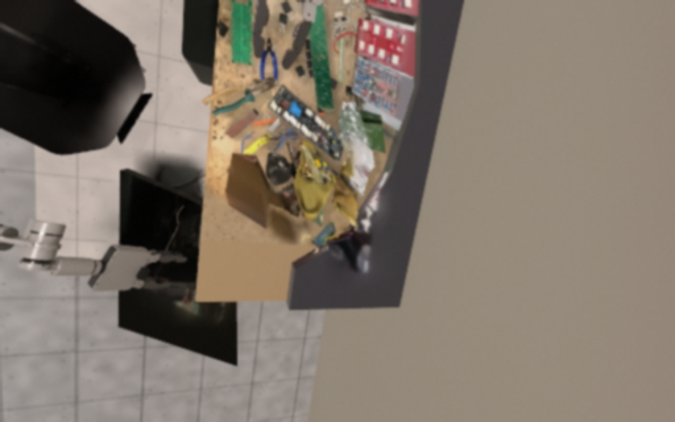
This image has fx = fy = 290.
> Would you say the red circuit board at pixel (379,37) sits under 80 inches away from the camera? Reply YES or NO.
YES.
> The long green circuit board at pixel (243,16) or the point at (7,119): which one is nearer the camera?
long green circuit board at pixel (243,16)
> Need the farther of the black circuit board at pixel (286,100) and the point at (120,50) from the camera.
point at (120,50)
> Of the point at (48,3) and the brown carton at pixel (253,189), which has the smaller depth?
brown carton at pixel (253,189)
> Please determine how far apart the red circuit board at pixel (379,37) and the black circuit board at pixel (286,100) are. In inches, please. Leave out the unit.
13.1
